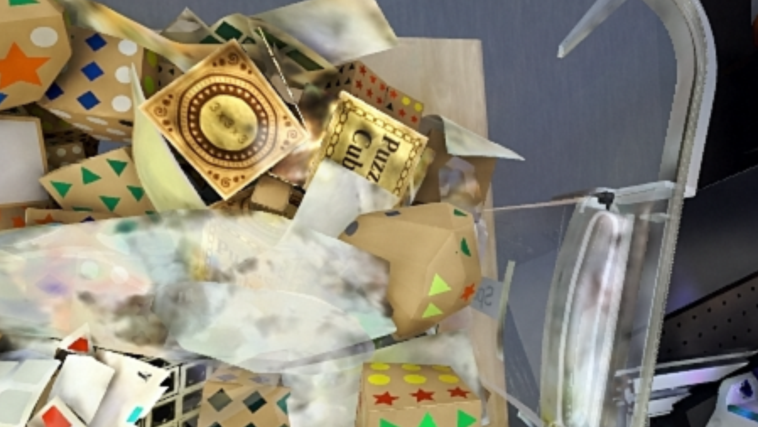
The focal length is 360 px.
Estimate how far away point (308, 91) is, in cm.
19.7
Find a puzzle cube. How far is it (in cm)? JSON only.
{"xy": [424, 416], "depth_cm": 16.7}
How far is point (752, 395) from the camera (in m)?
0.404
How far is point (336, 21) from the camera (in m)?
0.192
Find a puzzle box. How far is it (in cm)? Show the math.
Location: (194, 113)
Edge pixels: (182, 154), (273, 84)
Size in pixels = sqrt((273 - 182)**2 + (154 - 84)**2) = 115 px
Actual size ~ 5.9 cm
Distance from the camera = focal length * actual size / size in pixels = 360 * 5.9 / 115 = 18.5 cm
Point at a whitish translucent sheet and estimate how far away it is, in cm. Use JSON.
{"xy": [196, 314], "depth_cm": 19.2}
